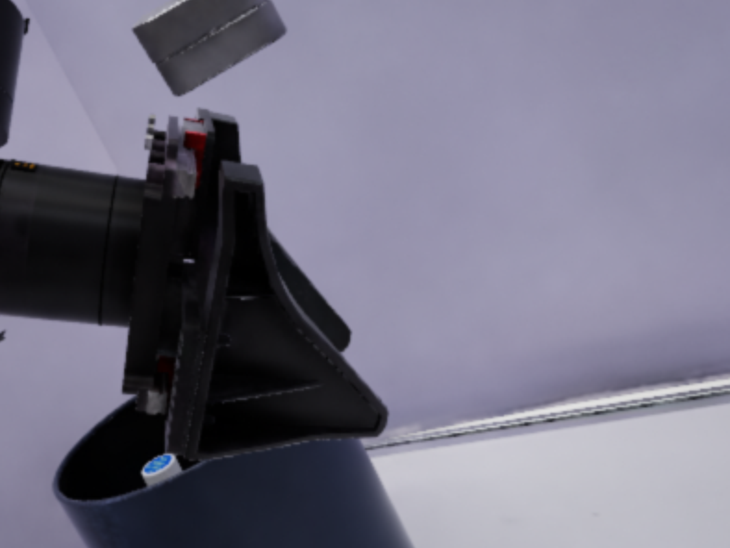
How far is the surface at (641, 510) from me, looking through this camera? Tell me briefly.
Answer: The depth of the surface at (641, 510) is 63.5 cm.
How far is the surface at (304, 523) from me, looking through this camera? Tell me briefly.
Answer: The depth of the surface at (304, 523) is 47.4 cm.
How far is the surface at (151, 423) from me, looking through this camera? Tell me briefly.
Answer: The depth of the surface at (151, 423) is 63.6 cm.
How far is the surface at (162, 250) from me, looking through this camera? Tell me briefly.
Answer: The depth of the surface at (162, 250) is 23.6 cm.
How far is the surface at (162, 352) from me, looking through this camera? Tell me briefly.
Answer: The depth of the surface at (162, 352) is 26.2 cm.
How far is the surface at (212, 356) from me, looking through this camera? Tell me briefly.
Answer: The depth of the surface at (212, 356) is 22.8 cm.
